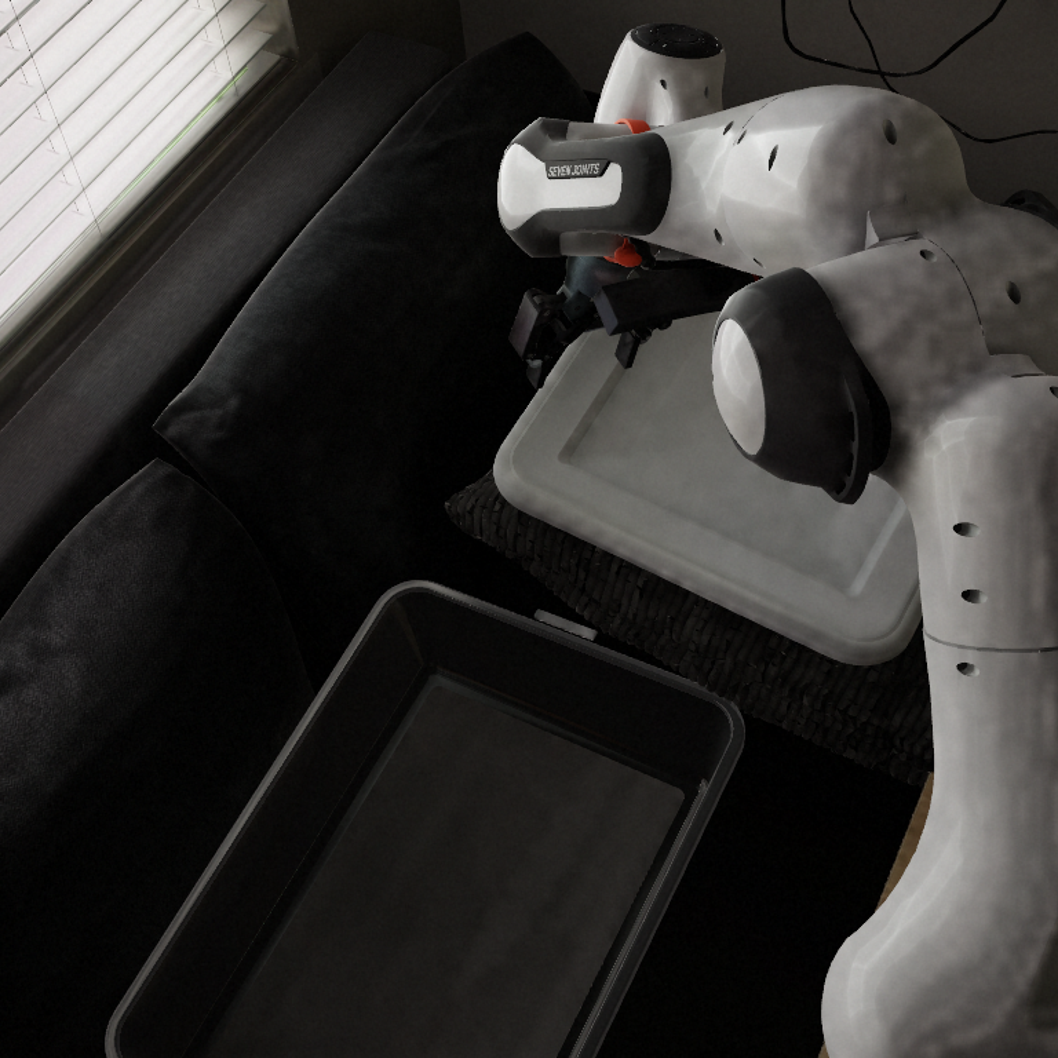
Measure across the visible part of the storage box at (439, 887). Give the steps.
True span: about 40.6 cm
Edge pixels: (250, 797), (632, 980)
Span in pixels = sqrt((632 - 250)^2 + (980 - 797)^2) = 424 px
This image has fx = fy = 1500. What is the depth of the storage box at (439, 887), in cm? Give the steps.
Depth = focal length * true span / span in pixels = 1500 * 40.6 / 424 = 143.6 cm
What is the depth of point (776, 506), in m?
1.414
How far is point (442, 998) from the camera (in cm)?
145.9
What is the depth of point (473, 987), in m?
1.460
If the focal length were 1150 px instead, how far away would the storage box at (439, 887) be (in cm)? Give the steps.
Depth = focal length * true span / span in pixels = 1150 * 40.6 / 424 = 110.1 cm
